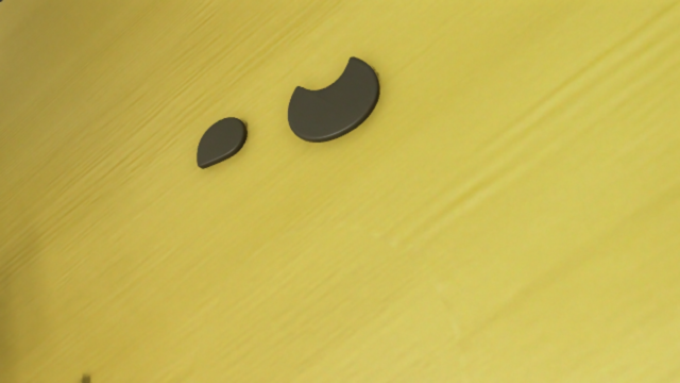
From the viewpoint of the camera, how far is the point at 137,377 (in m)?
0.179

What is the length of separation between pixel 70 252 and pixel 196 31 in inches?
5.76

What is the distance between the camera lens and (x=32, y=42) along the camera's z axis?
0.358m

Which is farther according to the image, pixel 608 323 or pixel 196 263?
pixel 196 263

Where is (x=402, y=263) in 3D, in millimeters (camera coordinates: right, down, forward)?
(22, 25, 151)

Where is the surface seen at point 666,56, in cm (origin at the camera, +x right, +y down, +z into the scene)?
(10.8, -4.4, 14.1)

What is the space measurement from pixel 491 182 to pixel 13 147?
323 millimetres

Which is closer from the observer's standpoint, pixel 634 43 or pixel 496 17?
pixel 634 43

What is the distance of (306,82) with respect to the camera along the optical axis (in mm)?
205

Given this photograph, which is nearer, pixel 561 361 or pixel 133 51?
pixel 561 361

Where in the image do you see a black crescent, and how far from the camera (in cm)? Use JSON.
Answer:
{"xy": [345, 100], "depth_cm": 18.5}

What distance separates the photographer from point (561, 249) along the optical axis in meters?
0.131

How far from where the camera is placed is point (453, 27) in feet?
0.596

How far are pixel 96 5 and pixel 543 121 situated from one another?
0.343 m

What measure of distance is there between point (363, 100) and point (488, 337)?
104mm

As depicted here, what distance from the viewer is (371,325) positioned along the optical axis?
14.7 cm

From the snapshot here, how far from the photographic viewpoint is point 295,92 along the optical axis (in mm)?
200

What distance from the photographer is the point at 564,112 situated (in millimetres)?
147
